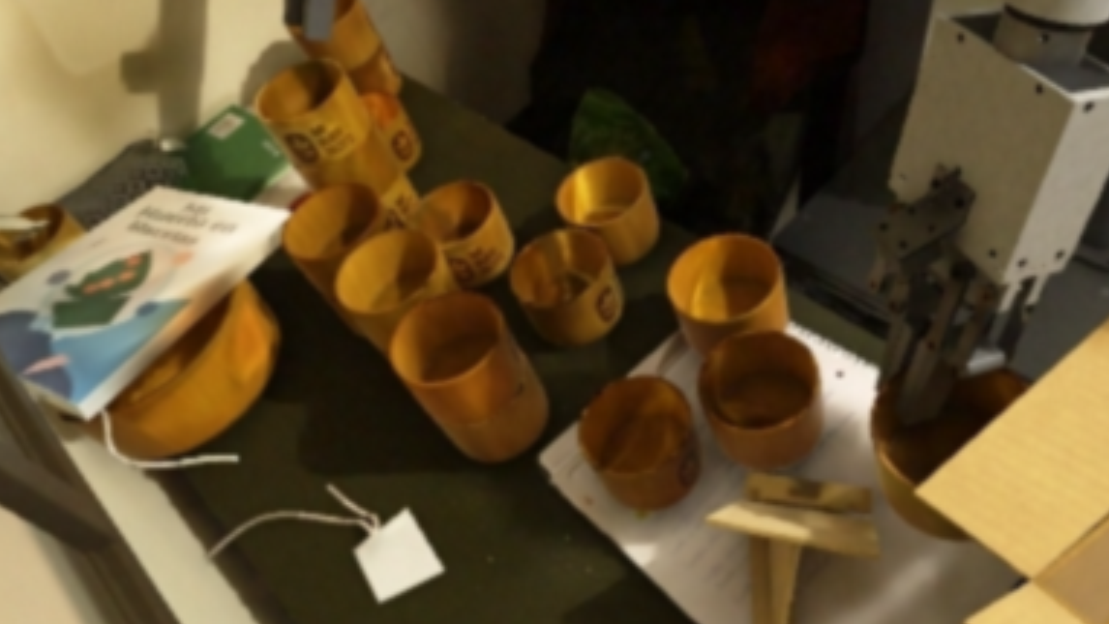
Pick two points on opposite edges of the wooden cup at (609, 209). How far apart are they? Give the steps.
Physical span ≈ 10.0 cm
Opposite edges: (586, 162), (635, 260)
Apparent span = √((635 - 586)² + (260 - 162)²) = 110 px
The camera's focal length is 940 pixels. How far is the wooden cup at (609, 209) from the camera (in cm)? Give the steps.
Depth = focal length · physical span / apparent span = 940 · 10.0 / 110 = 85.5 cm
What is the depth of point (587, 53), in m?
1.415
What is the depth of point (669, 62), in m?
1.392
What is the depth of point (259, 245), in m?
0.823
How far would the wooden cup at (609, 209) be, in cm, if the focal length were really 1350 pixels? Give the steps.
Depth = focal length · physical span / apparent span = 1350 · 10.0 / 110 = 122.7 cm
